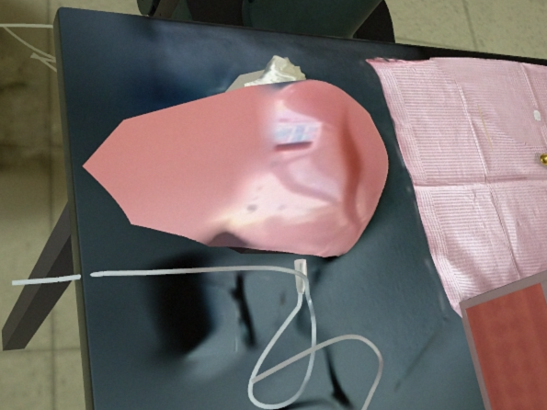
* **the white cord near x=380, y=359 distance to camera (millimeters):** 667
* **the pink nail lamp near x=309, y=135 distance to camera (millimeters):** 654
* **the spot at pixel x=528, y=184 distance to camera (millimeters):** 848
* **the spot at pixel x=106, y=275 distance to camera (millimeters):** 591
